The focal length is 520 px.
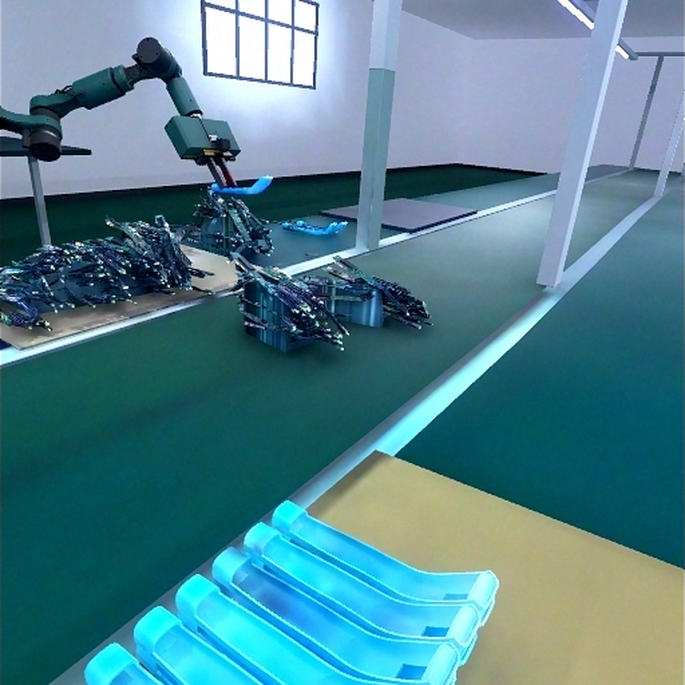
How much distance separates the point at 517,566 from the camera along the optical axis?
0.386 meters

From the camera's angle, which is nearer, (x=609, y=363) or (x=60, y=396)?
(x=60, y=396)

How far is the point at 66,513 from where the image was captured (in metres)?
0.421

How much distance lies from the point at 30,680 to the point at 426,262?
1083 mm

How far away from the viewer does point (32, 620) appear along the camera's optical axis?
1.094 ft

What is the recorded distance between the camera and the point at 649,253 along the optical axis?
1.481 meters

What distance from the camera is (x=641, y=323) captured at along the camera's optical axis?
3.035 feet

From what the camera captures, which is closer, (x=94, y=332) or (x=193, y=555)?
(x=193, y=555)

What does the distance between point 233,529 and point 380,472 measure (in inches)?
5.51

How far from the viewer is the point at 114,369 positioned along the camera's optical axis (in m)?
0.649

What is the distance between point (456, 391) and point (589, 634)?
33.4 cm

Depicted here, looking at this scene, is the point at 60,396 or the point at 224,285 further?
the point at 224,285

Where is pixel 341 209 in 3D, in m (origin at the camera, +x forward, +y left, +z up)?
(1.754, 0.002, 0.449)

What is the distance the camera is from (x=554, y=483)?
489 millimetres

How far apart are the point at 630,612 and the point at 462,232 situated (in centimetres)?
138.0

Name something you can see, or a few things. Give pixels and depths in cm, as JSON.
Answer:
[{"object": "grey metal post", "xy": [377, 125], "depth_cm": 116.6}]

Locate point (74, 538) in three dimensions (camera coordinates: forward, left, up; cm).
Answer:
(39.7, 20.5, -15.0)

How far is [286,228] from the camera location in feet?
4.738
